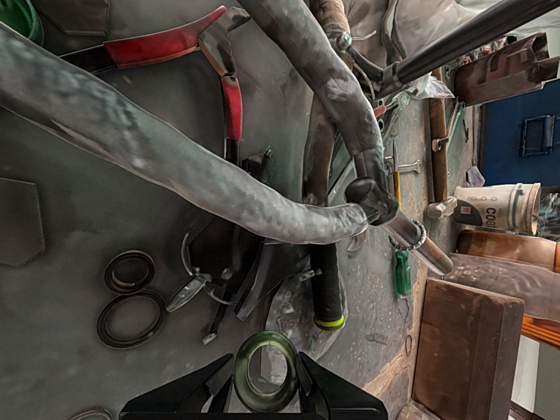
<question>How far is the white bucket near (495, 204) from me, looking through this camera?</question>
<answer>46.9 centimetres</answer>
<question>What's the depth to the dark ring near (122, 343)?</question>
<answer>15.7 centimetres</answer>
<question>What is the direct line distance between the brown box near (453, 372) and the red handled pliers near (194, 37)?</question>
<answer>66.4 centimetres</answer>
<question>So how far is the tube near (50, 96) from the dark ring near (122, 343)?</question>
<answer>17.0 centimetres</answer>
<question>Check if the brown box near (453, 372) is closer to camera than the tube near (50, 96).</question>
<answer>no</answer>
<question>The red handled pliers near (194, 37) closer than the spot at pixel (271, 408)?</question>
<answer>no</answer>
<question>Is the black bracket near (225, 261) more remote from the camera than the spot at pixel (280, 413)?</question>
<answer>yes</answer>
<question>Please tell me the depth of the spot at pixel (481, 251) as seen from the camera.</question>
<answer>52.8 centimetres</answer>
